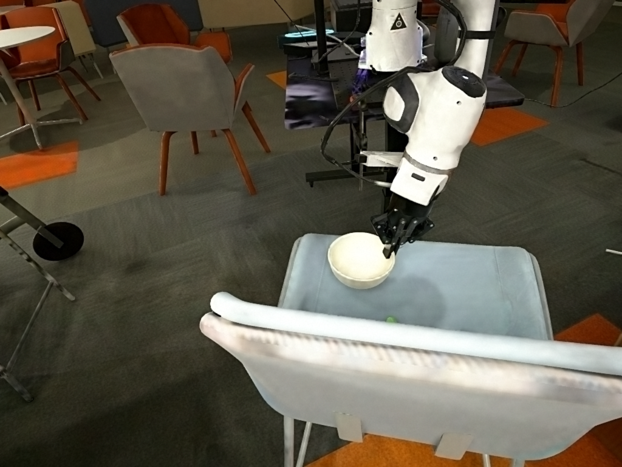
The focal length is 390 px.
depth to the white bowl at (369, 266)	0.82 metres
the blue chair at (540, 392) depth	0.31 metres
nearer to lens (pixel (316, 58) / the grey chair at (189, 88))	Pixel (316, 58)
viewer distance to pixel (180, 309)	1.63 metres
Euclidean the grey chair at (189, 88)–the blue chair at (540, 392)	1.93 metres
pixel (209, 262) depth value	1.84 metres
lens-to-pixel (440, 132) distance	0.58 metres
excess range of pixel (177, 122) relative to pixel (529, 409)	1.71 metres
